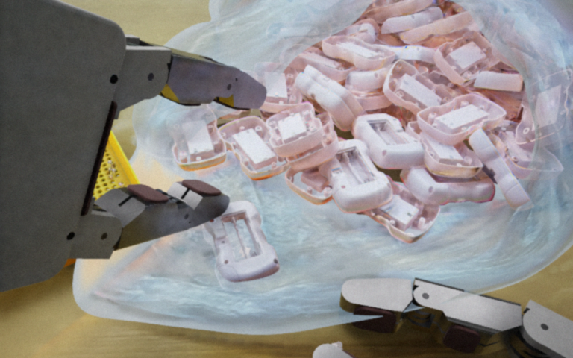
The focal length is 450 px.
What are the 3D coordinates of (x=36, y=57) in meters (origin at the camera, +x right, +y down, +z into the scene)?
(-0.113, -0.055, 0.203)

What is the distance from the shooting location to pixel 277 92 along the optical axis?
528 mm

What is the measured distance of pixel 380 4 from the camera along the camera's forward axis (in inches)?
25.06

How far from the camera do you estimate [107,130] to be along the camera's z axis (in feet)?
0.829

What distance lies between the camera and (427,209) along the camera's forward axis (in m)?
0.437

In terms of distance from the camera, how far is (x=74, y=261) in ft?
1.273

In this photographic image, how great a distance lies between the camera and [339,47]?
55.5 centimetres

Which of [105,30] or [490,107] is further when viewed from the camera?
[490,107]

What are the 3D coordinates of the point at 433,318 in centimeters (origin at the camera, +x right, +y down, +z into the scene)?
(10.9, 10.3, 33.1)

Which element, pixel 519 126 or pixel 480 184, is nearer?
pixel 480 184

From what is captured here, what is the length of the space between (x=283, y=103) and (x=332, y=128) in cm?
7.4

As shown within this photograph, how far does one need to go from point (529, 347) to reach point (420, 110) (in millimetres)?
271

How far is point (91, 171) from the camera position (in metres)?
0.257

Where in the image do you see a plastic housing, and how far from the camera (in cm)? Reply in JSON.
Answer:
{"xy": [351, 162], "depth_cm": 45.8}

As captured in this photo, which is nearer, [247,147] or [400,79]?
[247,147]

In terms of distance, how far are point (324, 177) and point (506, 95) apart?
25.4 cm

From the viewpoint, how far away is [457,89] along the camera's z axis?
0.538 metres

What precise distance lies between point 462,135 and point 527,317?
19.9 centimetres
